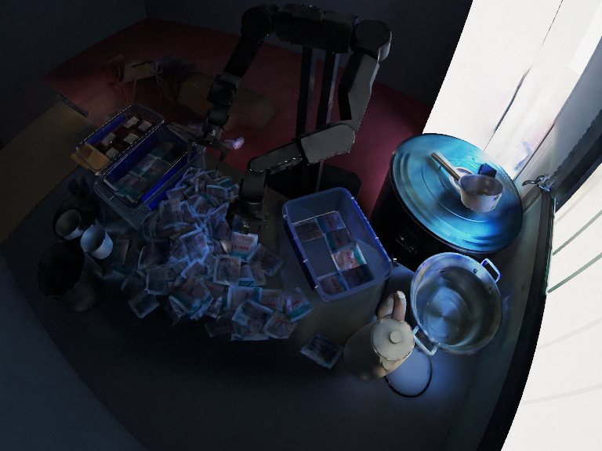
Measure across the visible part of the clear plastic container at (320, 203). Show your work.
Actual size ~ 25.7 cm
Edges: (297, 258), (370, 225)
Size in pixels = sqrt((370 - 297)**2 + (258 - 225)**2) = 80 px
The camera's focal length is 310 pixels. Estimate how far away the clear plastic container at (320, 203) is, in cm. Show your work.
Distance = focal length * actual size / size in pixels = 310 * 25.7 / 80 = 99.6 cm
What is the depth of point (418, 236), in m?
1.125
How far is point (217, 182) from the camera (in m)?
1.154
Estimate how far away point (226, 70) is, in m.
1.168
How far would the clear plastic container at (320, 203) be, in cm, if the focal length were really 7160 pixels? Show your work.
Distance = focal length * actual size / size in pixels = 7160 * 25.7 / 80 = 2300.2 cm
